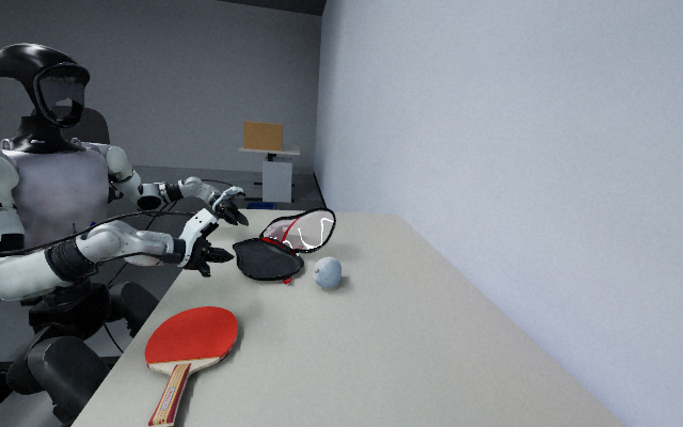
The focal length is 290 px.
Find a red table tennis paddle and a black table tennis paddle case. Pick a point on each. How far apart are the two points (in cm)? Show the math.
Red table tennis paddle: at (194, 345), depth ≈ 50.8 cm
Black table tennis paddle case: at (257, 253), depth ≈ 89.2 cm
Difference across the image ≈ 10.9 cm
Depth difference = 89.2 − 50.8 = 38.4 cm
Straight-line distance = √(difference across the image² + depth difference²) = √(10.9² + 38.4²) = 39.9 cm
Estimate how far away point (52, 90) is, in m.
0.545
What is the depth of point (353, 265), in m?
0.875
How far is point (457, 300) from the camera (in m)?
0.741
